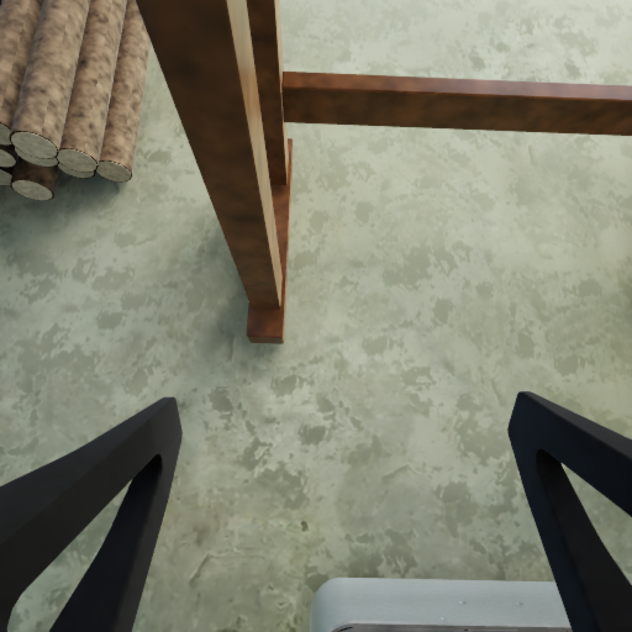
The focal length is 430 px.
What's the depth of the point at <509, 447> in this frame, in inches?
32.3 in
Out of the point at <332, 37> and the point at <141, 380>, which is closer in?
the point at <141, 380>
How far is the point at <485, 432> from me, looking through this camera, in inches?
32.6 in
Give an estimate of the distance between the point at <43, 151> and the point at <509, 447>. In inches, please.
41.2 in
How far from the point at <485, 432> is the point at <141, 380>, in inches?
26.7 in
